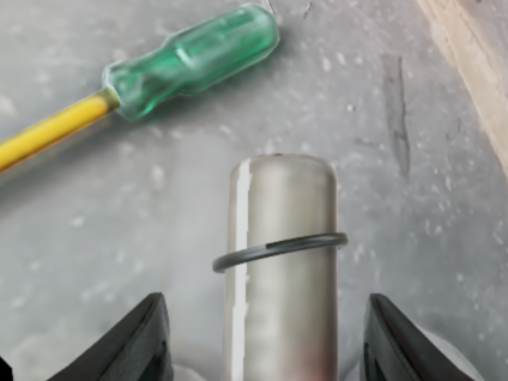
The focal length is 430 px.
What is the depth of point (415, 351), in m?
0.083
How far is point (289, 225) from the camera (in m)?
0.090
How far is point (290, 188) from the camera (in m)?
0.092
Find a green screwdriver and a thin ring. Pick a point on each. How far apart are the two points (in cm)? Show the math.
Green screwdriver: pixel (191, 59), depth ≈ 17.6 cm
Thin ring: pixel (239, 255), depth ≈ 8.9 cm
Gap across the image ≈ 8.0 cm
Depth gap = 17.6 − 8.9 = 8.7 cm
Total distance = √(gap across the image² + depth gap²) = √(8.0² + 8.7²) = 11.8 cm
